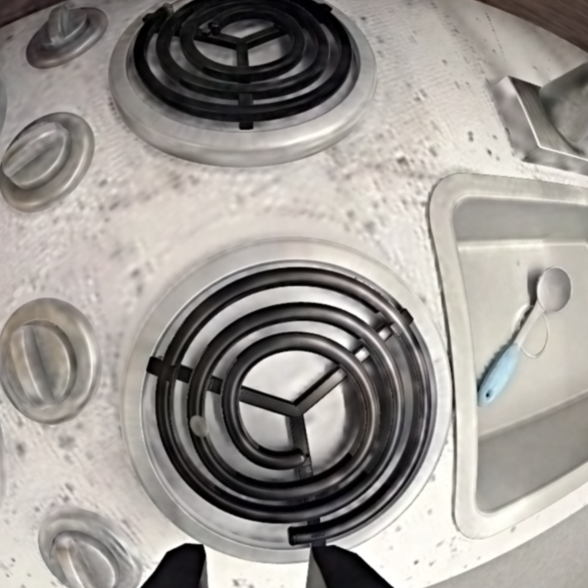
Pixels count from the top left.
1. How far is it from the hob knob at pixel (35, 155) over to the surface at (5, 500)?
0.17 metres
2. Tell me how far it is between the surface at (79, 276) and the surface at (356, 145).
0.13 metres
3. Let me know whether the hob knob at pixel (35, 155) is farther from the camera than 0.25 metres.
no
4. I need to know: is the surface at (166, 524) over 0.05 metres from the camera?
yes
